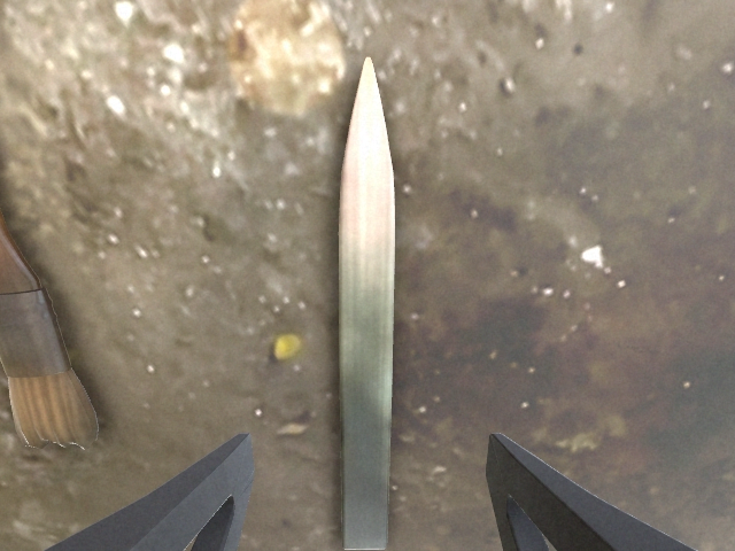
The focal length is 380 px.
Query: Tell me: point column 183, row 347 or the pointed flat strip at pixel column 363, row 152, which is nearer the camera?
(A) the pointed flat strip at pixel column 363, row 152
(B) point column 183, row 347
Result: A
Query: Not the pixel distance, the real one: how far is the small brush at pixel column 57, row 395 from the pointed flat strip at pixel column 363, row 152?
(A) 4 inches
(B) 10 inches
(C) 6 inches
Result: C
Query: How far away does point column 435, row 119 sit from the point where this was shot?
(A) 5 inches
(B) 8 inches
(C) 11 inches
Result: A
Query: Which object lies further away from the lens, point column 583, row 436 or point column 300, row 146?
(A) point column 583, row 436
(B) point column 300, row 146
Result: A
